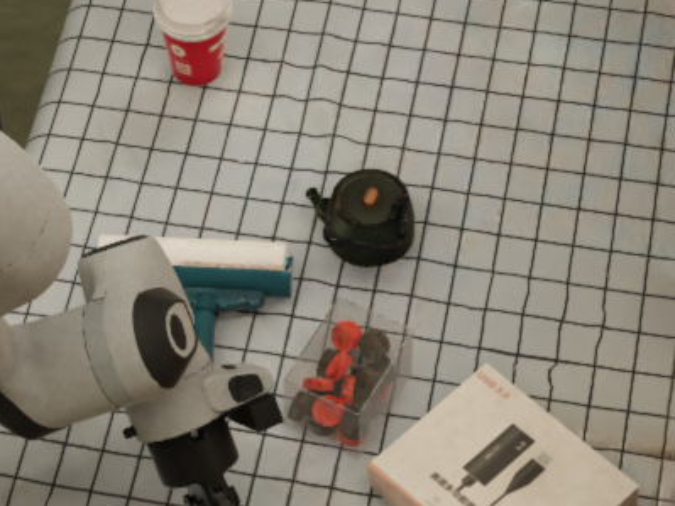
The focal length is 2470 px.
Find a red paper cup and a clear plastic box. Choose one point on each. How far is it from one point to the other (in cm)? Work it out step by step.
Red paper cup: pixel (198, 55), depth ≈ 262.8 cm
Clear plastic box: pixel (359, 376), depth ≈ 234.2 cm
Offset in the image plane ≈ 35.6 cm
Depth offset = 262.8 − 234.2 = 28.6 cm
Total distance = √(offset in the image plane² + depth offset²) = √(35.6² + 28.6²) = 45.7 cm
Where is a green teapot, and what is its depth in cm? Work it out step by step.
Position in the image: (342, 239)
Opposite edges: (349, 174), (384, 265)
Apparent size = √((384 − 349)² + (265 − 174)²) = 97 px
Physical size ≈ 10.0 cm
Depth = focal length × physical size ÷ apparent size = 2470 × 10.0 ÷ 97 = 254.6 cm
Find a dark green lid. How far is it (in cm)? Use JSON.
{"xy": [369, 203], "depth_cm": 248.8}
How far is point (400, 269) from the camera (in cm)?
250.9
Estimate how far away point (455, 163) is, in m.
2.59
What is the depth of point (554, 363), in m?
2.43
